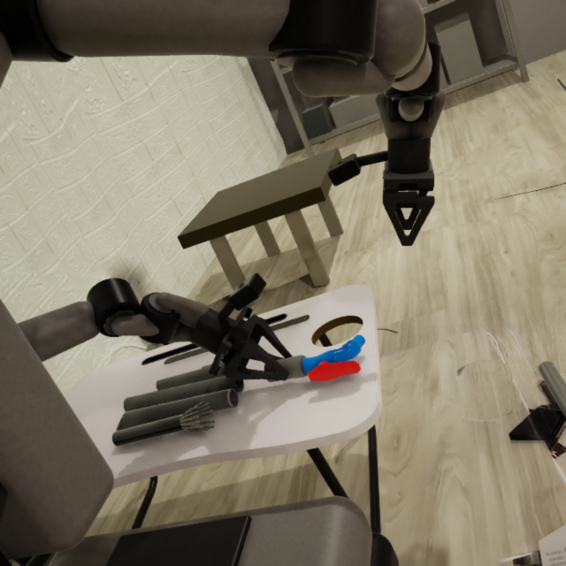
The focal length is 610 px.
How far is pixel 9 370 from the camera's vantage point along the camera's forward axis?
1.632 feet

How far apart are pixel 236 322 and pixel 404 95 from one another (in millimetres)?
374

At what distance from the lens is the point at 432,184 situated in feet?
2.61

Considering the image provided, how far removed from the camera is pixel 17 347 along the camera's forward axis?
0.51 metres

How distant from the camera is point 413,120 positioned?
2.519 feet

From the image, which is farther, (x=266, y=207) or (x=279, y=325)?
(x=266, y=207)

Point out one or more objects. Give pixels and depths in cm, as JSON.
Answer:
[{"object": "low table", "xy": [281, 182], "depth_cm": 196.2}, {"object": "blue valve", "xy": [332, 364], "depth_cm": 81.6}, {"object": "gray frayed pipe", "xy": [164, 428], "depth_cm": 87.4}]

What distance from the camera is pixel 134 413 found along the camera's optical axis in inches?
37.01

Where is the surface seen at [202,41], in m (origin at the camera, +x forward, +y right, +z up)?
(0.439, -0.058, 0.173)

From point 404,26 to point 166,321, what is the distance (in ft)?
1.63

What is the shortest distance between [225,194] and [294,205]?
47.9cm

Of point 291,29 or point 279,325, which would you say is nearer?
point 291,29

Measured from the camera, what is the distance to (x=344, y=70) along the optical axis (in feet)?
1.55

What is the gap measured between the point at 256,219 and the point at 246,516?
1142 mm

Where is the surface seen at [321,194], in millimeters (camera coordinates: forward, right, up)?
(1727, 108, 251)

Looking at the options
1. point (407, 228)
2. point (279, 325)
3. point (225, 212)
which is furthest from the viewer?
point (225, 212)

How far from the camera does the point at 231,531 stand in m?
0.75

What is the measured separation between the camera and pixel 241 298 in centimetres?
81.4
